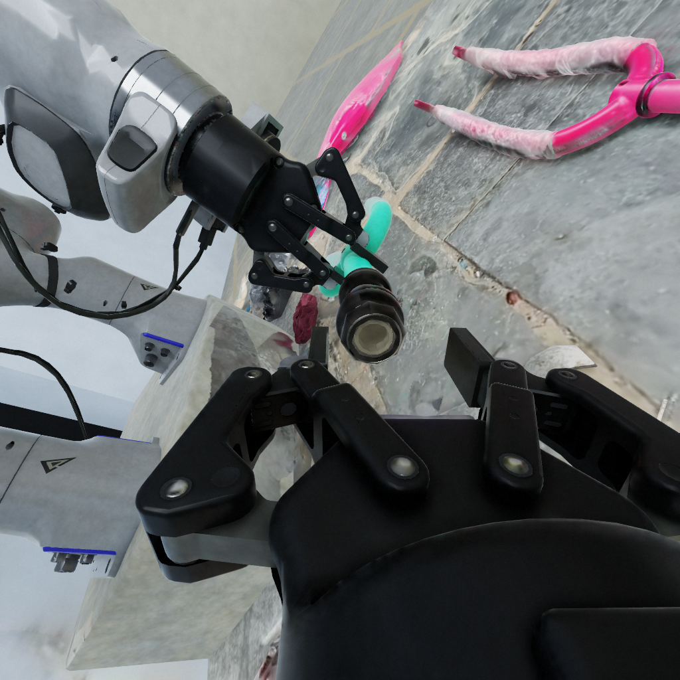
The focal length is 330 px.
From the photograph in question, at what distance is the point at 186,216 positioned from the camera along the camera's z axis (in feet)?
0.96

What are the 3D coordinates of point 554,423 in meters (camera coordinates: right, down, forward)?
(0.078, 0.030, 0.121)

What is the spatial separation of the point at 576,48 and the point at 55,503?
0.80 meters

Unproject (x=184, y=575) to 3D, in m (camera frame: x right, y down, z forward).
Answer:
(-0.036, 0.054, 0.077)

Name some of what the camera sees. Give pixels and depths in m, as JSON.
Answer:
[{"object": "black faceted ring", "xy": [355, 317], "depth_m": 0.167}, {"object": "pink bicycle fork", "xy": [597, 57], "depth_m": 0.360}]

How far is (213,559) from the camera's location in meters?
0.07

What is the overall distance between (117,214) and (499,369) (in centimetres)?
26.8

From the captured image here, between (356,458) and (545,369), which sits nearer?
(356,458)

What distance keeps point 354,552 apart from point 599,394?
95 millimetres

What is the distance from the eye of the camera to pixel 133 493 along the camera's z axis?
421 mm

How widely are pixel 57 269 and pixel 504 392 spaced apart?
71.2cm

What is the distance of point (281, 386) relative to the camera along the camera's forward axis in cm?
11.8

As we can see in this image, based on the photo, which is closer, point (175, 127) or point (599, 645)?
point (599, 645)

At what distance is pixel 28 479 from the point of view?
37.5cm

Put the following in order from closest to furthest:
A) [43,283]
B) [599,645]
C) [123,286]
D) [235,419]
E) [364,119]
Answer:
[599,645]
[235,419]
[43,283]
[123,286]
[364,119]

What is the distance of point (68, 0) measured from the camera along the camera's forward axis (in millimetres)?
213

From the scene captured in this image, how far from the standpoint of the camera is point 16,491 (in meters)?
0.37

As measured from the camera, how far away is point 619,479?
0.10 m
